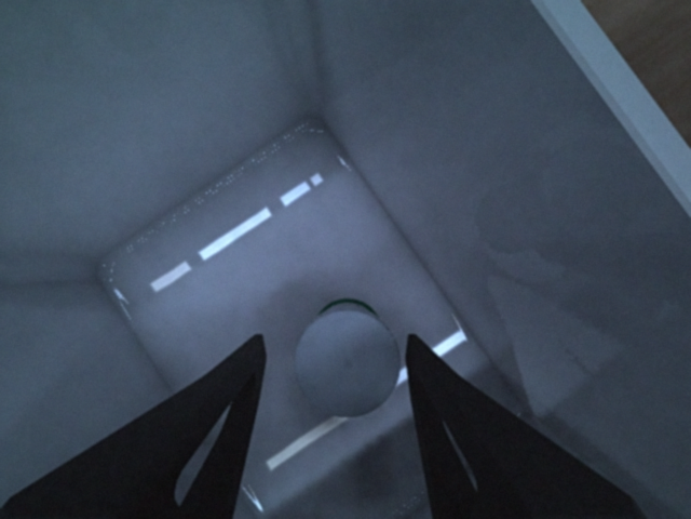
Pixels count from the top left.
Q1. Figure out whether point (543,330) or point (79,183) is nearer the camera.
A1. point (543,330)

Q2. whats closer to the camera point (332,115) or point (497,440)
A2. point (497,440)

Q3. How far from the camera would you say point (408,177) is?
A3. 4.4 inches

Q4. Please report the distance between the lens and point (207,297).
A4. 6.5 inches

Q5. In this picture, how far from the camera is point (478,377)?
A5. 6.4 inches

